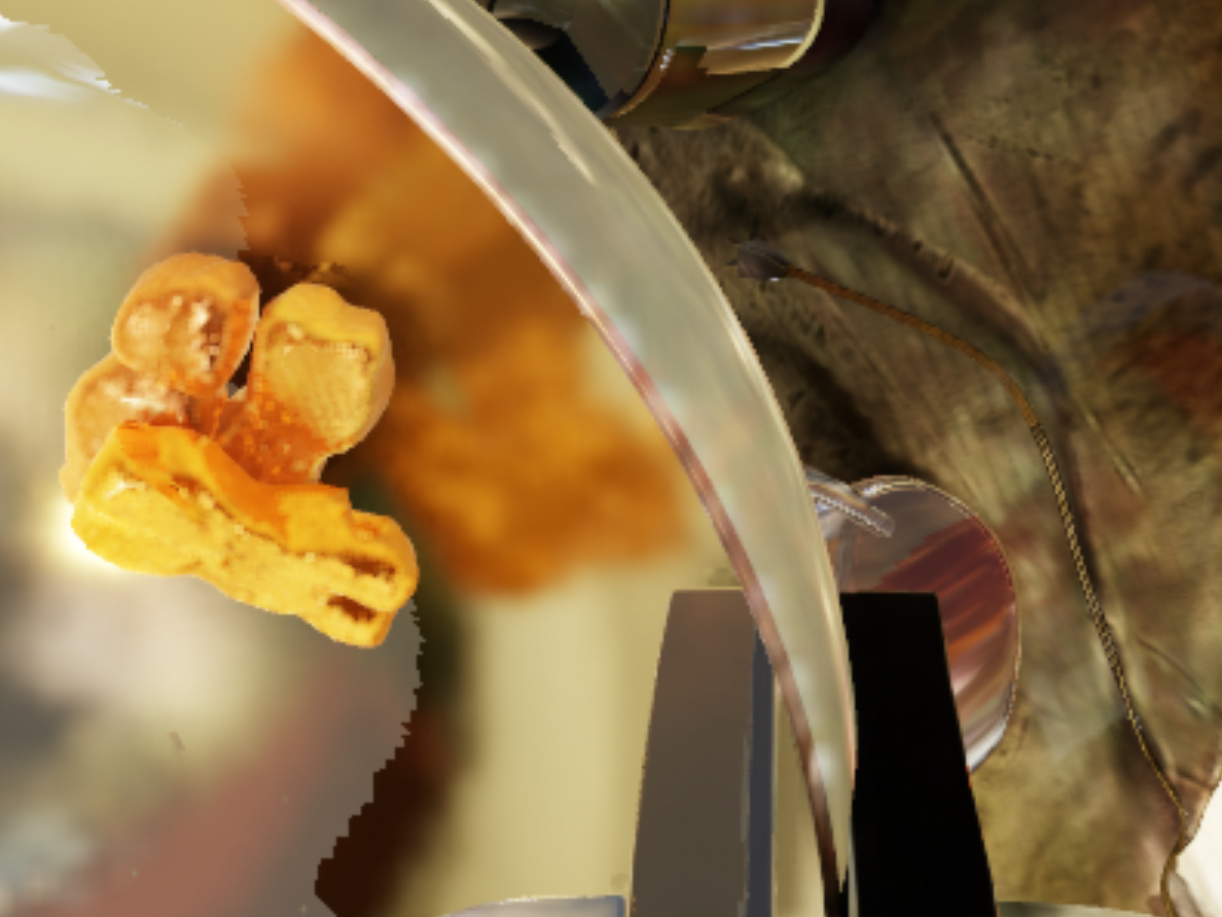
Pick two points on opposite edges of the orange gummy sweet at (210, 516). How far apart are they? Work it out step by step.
Real size ≈ 2.8 cm
Endpoints: (84, 475), (415, 584)
Apparent size = √((415 − 84)² + (584 − 475)²) = 348 px
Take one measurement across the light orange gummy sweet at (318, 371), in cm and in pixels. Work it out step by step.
Real size ≈ 1.7 cm
Endpoints: (270, 484), (348, 303)
Apparent size = √((348 − 270)² + (484 − 303)²) = 197 px
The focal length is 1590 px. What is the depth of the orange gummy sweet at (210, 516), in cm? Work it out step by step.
Depth = focal length × real size / apparent size = 1590 × 2.8 / 348 = 12.8 cm
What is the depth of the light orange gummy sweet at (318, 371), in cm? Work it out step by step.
Depth = focal length × real size / apparent size = 1590 × 1.7 / 197 = 13.7 cm
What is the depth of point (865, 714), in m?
0.089
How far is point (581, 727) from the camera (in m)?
0.138
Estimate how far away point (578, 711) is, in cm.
13.9
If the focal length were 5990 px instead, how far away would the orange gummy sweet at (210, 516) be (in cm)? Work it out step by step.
Depth = focal length × real size / apparent size = 5990 × 2.8 / 348 = 48.2 cm
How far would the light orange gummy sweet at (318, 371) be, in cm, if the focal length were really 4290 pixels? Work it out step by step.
Depth = focal length × real size / apparent size = 4290 × 1.7 / 197 = 37.0 cm
